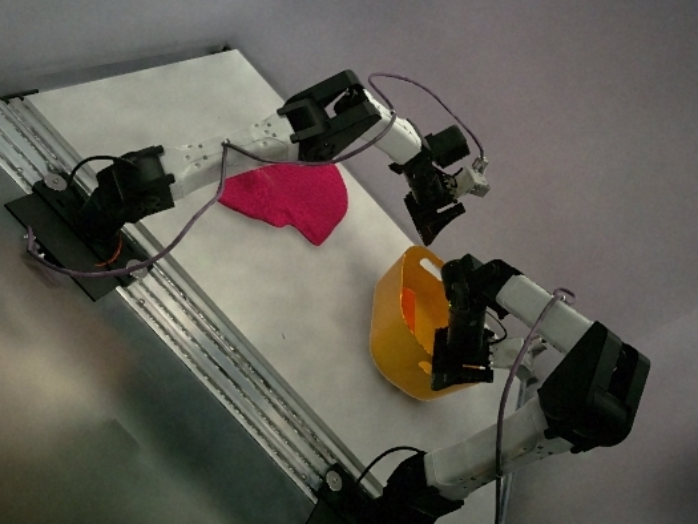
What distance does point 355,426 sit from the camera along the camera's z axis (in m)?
1.02

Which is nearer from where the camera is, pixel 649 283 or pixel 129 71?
pixel 129 71

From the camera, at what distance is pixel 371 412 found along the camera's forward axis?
1.07m

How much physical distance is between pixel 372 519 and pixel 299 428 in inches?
6.63

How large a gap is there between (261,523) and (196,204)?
1.820 feet

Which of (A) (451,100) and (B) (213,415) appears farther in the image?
(A) (451,100)

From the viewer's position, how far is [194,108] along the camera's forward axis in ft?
4.06

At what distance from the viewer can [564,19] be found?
1270 mm

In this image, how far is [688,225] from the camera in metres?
1.35

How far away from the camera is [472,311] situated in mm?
936

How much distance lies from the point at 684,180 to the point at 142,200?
1111 millimetres

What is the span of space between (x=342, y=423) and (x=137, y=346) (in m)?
0.38

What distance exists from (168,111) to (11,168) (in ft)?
1.30

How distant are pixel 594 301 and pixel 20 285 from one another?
1.25m

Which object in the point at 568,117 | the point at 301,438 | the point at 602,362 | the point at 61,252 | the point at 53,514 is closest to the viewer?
the point at 53,514

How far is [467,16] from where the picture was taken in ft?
4.35

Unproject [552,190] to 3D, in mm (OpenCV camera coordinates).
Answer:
(459, -161, 1414)

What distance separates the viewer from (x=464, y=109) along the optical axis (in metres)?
1.41

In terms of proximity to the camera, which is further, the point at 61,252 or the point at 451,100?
the point at 451,100

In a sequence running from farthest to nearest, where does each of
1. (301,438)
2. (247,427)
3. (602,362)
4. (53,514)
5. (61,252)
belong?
(301,438) > (247,427) > (61,252) > (602,362) > (53,514)

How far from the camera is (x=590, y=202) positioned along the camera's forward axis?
139.7 cm

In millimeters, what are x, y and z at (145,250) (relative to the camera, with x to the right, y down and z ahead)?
(-329, -18, 940)

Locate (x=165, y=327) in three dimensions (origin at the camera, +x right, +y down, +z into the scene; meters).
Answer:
(-0.270, 0.097, 0.857)
